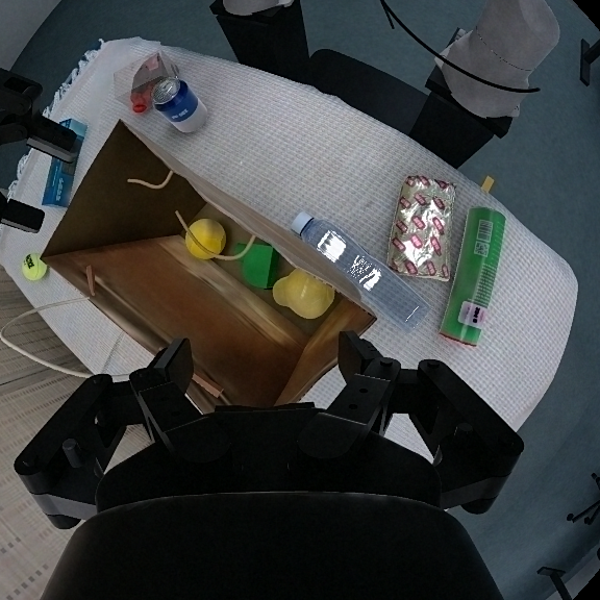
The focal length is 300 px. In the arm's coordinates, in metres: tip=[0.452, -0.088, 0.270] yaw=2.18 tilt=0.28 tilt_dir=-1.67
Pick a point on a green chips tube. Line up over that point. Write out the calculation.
Green chips tube: at (468, 275)
Spot straight below the gripper: (303, 306)
Offset right in the picture ≈ 0.242 m
Offset up in the picture ≈ 0.035 m
Picture right, in the arm's axes = (cos(yaw), sin(yaw)) = (cos(2.18), sin(2.18)) = (-0.572, 0.820)
Picture up, in the arm's axes = (-sin(yaw), cos(yaw)) = (-0.820, -0.572)
Move = offset right · picture right + offset up · picture up = 0.242 · (-0.572, 0.820) + 0.035 · (-0.820, -0.572) = (-0.167, 0.178) m
New position = tip + move = (0.452, -0.088) + (-0.167, 0.178) = (0.285, 0.090) m
Length of the move = √((-0.167)² + 0.178²) = 0.244 m
Lined up before moving (within 0.02 m)? 0.244 ≥ 0.02, so no
